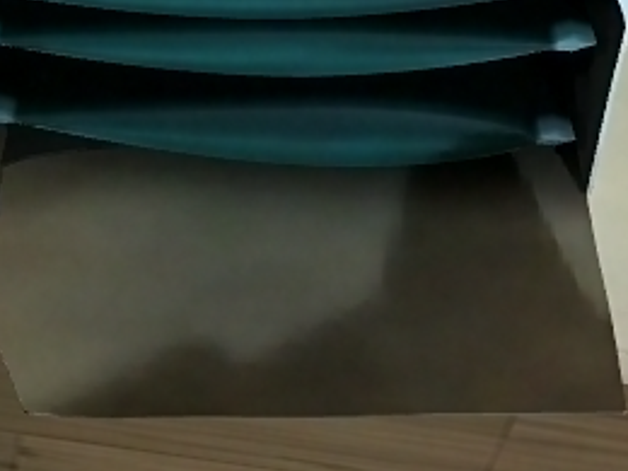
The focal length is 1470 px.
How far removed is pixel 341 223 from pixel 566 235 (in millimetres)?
23

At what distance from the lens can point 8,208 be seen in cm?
15.4

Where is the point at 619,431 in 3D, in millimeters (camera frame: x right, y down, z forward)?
(296, 189, 1442)

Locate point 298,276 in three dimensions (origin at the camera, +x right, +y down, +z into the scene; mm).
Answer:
(-2, 4, 152)

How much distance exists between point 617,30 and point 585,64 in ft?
0.043

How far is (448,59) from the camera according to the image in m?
0.146

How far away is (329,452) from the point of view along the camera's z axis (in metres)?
1.456

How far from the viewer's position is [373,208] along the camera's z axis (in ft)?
0.511

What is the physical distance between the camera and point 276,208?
6.13 inches

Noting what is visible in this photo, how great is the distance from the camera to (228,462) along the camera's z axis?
1.463 meters

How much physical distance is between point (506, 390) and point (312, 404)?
1.9 cm

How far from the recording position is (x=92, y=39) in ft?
0.471

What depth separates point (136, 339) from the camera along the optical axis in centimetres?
14.8

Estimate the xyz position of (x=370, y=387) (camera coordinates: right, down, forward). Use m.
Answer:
(0.006, 0.015, 0.146)

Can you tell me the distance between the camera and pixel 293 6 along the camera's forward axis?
0.141 m

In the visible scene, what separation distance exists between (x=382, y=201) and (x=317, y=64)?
0.018 metres

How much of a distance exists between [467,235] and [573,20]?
2.5cm
